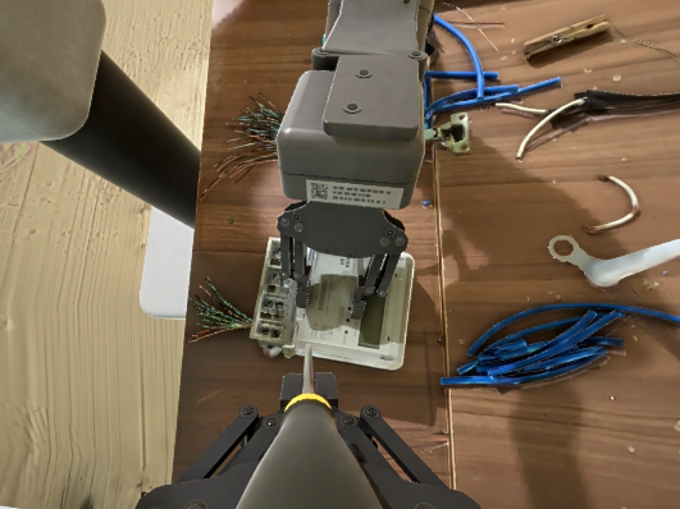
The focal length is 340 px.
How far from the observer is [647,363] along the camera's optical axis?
29.2 cm

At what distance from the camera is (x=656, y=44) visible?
0.34 m

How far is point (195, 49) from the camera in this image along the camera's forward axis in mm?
1368

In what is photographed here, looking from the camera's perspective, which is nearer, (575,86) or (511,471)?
(511,471)

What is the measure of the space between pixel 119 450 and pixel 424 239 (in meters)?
1.40

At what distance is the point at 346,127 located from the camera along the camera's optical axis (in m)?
0.09

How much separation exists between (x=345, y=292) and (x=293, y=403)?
19.2 cm

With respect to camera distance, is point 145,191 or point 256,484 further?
point 145,191

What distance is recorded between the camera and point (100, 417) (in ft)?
3.83

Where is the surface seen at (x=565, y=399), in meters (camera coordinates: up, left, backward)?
(-0.118, -0.180, -0.296)

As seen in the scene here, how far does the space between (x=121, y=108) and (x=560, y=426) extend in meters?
0.53

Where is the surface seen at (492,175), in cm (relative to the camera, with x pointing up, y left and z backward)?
(7.6, -14.3, -34.2)

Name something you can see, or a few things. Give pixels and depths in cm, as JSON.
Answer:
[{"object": "white nozzle", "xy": [598, 278], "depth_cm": 30.1}, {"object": "blue sleeve", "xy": [537, 377], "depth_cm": 29.7}, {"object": "blue sleeves", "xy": [557, 79], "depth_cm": 34.5}, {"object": "loose wire strands", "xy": [234, 324], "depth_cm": 31.3}]

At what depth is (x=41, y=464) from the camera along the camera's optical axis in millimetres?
1185

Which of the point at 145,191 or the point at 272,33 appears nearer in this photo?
the point at 272,33

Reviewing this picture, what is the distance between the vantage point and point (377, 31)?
0.13 m

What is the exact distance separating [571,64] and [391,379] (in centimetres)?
34.9

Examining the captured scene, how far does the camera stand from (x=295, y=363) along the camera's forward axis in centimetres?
32.1
